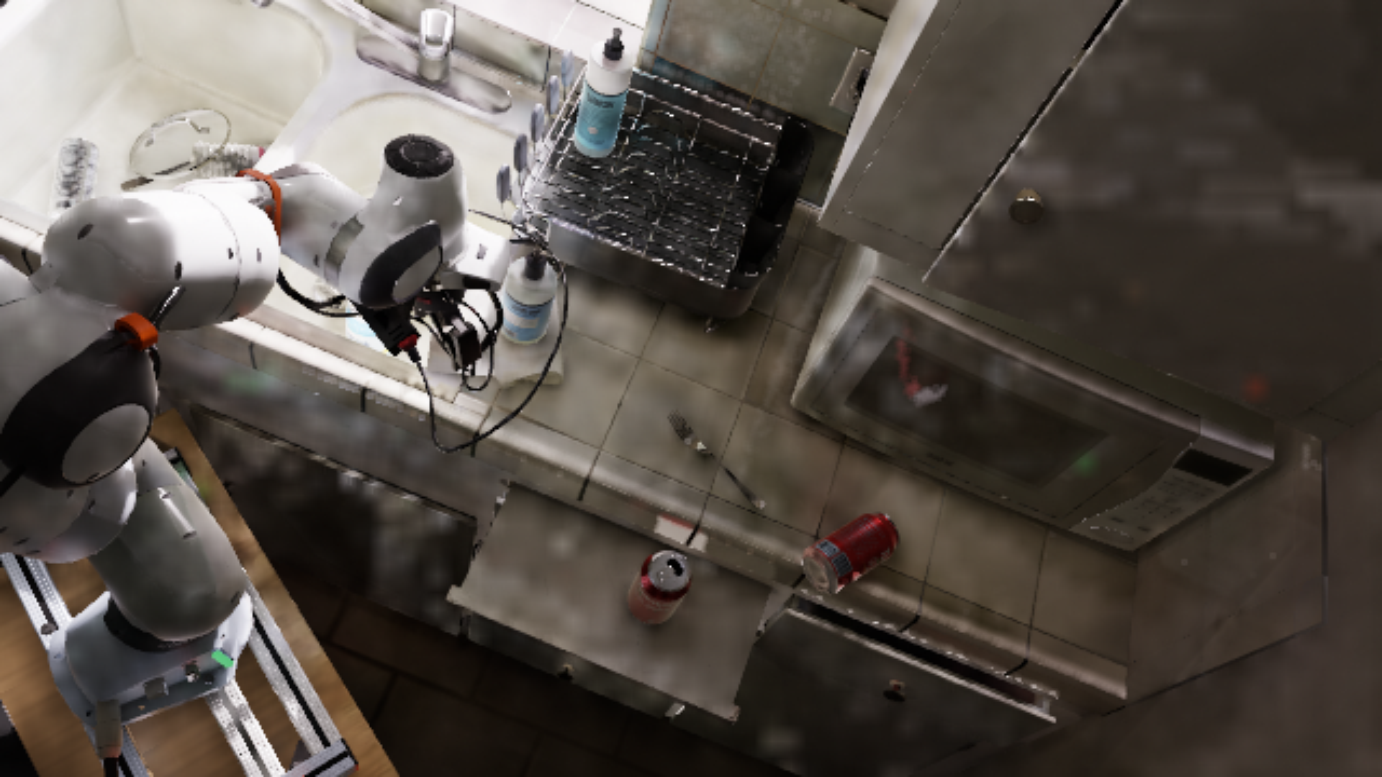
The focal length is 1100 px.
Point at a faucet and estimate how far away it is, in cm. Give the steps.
Pixel: (378, 50)
Edges: (356, 42), (511, 107)
Apparent size = √((511 − 356)² + (107 − 42)²) = 168 px
Actual size ≈ 25.3 cm
Depth = focal length × actual size ÷ apparent size = 1100 × 25.3 ÷ 168 = 165.7 cm
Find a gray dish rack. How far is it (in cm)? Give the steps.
Pixel: (711, 260)
Edges: (531, 121), (781, 240)
Apparent size = √((781 − 531)² + (240 − 121)²) = 277 px
Actual size ≈ 38.8 cm
Depth = focal length × actual size ÷ apparent size = 1100 × 38.8 ÷ 277 = 154.1 cm
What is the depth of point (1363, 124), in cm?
89.4
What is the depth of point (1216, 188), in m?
0.985
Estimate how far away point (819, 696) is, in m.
1.755
